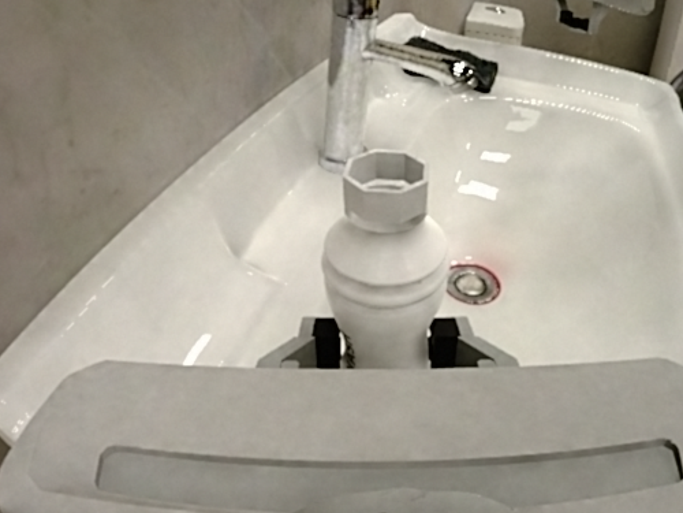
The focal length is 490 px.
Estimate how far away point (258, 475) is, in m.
0.10
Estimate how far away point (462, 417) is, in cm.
11.8
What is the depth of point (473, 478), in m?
0.10
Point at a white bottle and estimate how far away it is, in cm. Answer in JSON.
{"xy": [361, 259], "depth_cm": 13.9}
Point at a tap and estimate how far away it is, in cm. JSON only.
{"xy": [349, 0], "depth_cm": 37.4}
